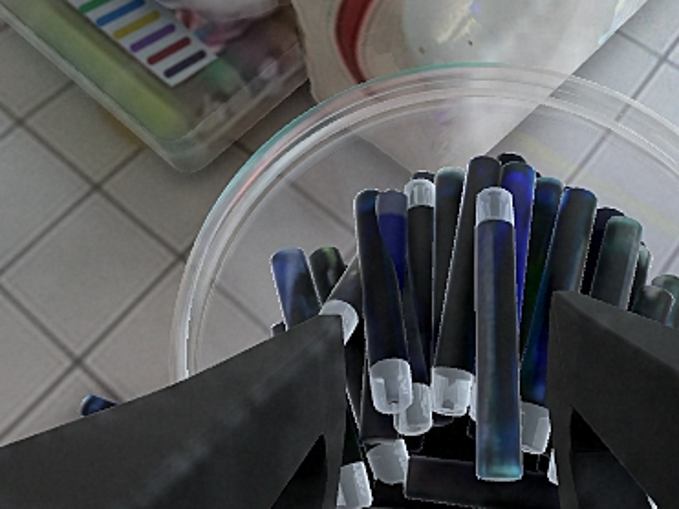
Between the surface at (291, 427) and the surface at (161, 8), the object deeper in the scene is the surface at (161, 8).
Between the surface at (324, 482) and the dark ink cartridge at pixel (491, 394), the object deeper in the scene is the dark ink cartridge at pixel (491, 394).
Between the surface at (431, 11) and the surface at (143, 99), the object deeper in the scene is the surface at (143, 99).
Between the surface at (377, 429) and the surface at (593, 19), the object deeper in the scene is the surface at (593, 19).
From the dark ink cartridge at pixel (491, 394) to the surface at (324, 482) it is 50 mm.
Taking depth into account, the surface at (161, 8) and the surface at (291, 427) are 269 mm apart.
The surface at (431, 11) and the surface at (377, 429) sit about 140 mm from each other.
